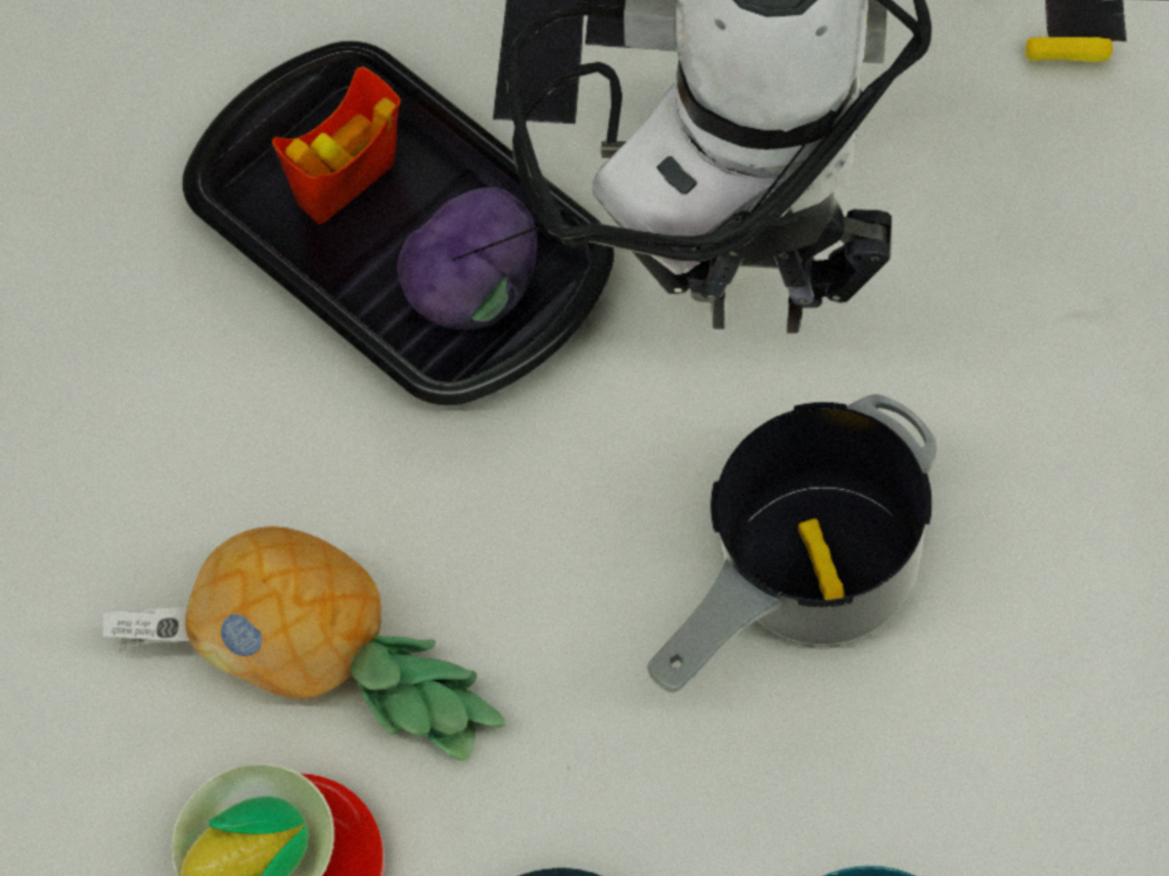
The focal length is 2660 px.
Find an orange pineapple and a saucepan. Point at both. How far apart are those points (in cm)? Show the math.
Orange pineapple: pixel (271, 577), depth ≈ 138.4 cm
Saucepan: pixel (754, 516), depth ≈ 150.3 cm
Difference in the image plane ≈ 24.7 cm
Depth difference = 150.3 − 138.4 = 11.9 cm
Straight-line distance = √(difference in the image plane² + depth difference²) = √(24.7² + 11.9²) = 27.4 cm
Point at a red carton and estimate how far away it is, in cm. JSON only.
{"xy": [335, 195], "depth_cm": 156.0}
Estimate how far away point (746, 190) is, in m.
1.249
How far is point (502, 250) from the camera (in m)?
1.512
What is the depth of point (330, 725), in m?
1.434
